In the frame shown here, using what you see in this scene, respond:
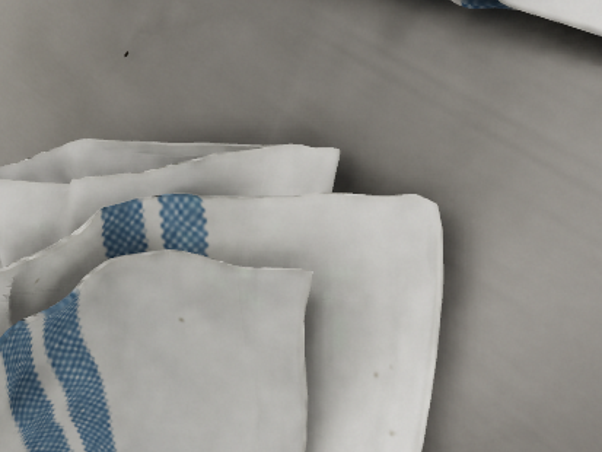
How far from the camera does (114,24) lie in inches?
9.24

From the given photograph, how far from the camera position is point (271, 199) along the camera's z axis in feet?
0.56

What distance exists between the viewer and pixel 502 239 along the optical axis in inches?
6.40

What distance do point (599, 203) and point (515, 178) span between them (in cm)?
2.0

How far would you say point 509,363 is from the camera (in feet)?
0.53

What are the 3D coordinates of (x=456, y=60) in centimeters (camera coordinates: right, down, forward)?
(3.8, -3.9, 17.0)

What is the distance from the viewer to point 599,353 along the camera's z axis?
5.91 inches

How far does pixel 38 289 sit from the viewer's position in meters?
0.17

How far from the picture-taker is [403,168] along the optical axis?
17.7cm

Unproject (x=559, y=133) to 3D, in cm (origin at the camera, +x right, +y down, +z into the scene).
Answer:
(5.8, -2.0, 15.7)

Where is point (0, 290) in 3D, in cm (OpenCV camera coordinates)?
(-7.2, 1.6, 15.2)

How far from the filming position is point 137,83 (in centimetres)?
22.9

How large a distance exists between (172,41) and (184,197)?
77 mm

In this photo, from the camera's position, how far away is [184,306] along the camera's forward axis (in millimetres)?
169
